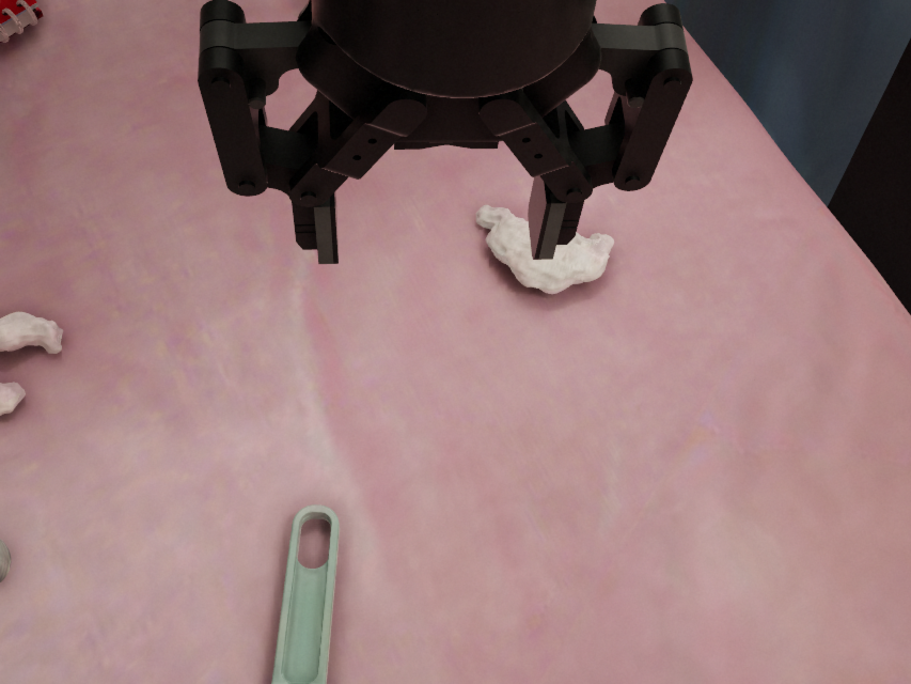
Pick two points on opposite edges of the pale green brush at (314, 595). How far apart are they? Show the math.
True span ≈ 2.2 cm
Endpoints: (283, 592), (334, 598)
Span in the image = sqrt((334 - 283)^2 + (598 - 592)^2) = 51 px
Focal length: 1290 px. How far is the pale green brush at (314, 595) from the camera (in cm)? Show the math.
Depth = focal length * true span / span in the image = 1290 * 2.2 / 51 = 55.6 cm
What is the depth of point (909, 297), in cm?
86.2
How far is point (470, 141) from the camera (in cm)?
38.4
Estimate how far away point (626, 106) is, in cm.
39.2
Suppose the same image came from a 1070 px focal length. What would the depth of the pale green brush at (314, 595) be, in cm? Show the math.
Depth = focal length * true span / span in the image = 1070 * 2.2 / 51 = 46.2 cm
